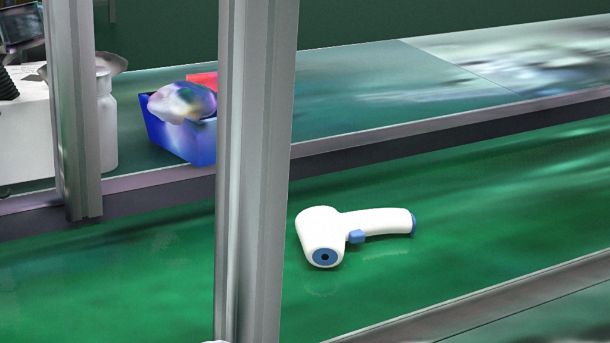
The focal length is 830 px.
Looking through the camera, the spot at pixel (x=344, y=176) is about 43 inches away.
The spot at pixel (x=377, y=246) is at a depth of 37 inches.
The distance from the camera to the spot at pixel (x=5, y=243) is 35 inches.
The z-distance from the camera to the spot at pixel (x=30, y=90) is 36 inches.
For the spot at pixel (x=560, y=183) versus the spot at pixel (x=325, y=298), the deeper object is the spot at pixel (x=560, y=183).
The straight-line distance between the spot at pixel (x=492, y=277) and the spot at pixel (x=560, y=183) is 11 inches.
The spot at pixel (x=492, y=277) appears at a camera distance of 35 inches.
